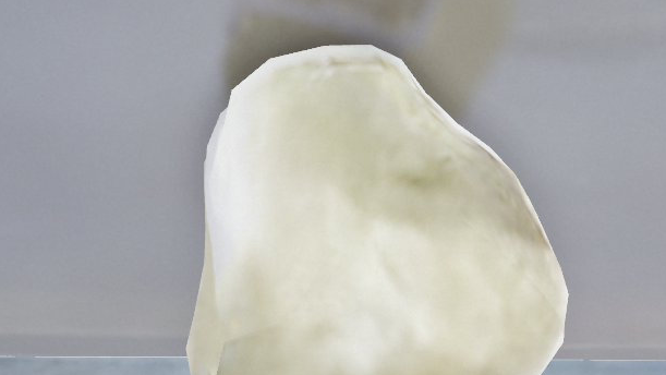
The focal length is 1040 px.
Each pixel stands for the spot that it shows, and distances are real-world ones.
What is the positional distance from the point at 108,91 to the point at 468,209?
2.49 inches

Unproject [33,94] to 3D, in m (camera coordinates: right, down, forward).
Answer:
(-0.046, -0.014, 0.161)

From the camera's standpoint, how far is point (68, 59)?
15.5cm

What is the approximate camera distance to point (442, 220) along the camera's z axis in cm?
12.5

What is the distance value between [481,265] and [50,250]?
0.303 ft

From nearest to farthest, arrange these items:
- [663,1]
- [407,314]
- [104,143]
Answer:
[407,314] → [663,1] → [104,143]

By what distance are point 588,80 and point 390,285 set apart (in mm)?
54

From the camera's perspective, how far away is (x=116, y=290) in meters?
0.196

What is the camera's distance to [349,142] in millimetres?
130

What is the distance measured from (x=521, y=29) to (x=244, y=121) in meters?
0.043

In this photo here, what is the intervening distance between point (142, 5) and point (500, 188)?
5.7 centimetres

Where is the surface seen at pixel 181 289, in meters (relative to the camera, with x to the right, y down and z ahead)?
(-0.028, 0.019, 0.195)

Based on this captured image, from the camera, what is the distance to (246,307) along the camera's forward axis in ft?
0.410

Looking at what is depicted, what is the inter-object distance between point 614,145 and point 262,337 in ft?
0.237

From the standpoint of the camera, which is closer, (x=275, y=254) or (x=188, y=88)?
(x=275, y=254)

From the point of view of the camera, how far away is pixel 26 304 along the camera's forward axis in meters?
0.200

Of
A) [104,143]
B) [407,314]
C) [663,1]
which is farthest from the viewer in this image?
[104,143]

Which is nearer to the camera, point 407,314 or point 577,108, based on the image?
point 407,314

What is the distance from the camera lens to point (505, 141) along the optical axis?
0.165 metres

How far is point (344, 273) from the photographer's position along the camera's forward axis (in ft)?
0.400

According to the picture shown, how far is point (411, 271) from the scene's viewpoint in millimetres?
122

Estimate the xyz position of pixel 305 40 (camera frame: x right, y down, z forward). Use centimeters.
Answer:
(-0.4, -2.1, 15.2)

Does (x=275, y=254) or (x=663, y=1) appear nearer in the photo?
(x=275, y=254)
